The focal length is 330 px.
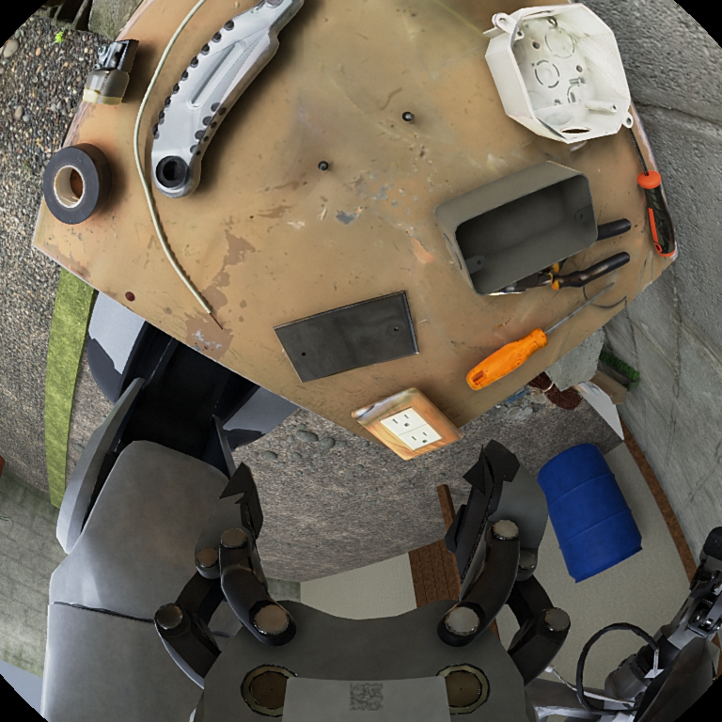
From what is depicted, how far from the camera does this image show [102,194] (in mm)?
154

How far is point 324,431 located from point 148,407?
1.009 m

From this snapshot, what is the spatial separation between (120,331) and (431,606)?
79.8 centimetres

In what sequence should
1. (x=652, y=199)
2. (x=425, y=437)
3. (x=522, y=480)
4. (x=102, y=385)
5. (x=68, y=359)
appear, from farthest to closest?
(x=68, y=359) → (x=102, y=385) → (x=425, y=437) → (x=652, y=199) → (x=522, y=480)

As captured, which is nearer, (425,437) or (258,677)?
(258,677)

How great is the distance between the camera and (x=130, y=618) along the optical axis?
6.39 inches

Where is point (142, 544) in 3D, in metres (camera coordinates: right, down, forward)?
(-0.187, 0.157, 0.207)

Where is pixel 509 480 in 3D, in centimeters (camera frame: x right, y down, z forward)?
(4.7, 3.8, 9.2)

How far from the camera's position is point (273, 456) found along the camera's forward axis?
1.596 m

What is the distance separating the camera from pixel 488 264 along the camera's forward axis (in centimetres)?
22.3

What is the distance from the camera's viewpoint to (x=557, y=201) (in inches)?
7.84

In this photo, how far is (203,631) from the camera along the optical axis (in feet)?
0.197

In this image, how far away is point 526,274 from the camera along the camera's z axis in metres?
0.196

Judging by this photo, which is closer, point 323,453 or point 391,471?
point 323,453

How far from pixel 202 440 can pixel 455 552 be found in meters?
0.641

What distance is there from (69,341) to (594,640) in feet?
5.475

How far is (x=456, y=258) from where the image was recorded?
197 millimetres
